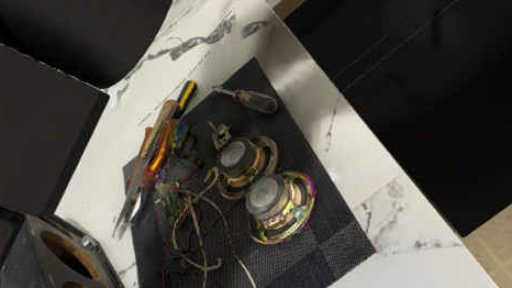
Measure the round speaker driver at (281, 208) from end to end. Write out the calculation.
Real span ~ 7.2 cm
Edge pixels: (247, 208), (315, 208)
Span in pixels = 315 - 247 = 68 px
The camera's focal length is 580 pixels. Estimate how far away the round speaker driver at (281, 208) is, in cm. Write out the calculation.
Depth = focal length * real span / span in pixels = 580 * 7.2 / 68 = 61.4 cm
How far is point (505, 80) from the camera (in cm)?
113.7
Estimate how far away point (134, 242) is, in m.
0.77
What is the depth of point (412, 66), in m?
1.23
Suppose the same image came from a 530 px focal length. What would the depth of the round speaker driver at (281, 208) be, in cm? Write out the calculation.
Depth = focal length * real span / span in pixels = 530 * 7.2 / 68 = 56.1 cm
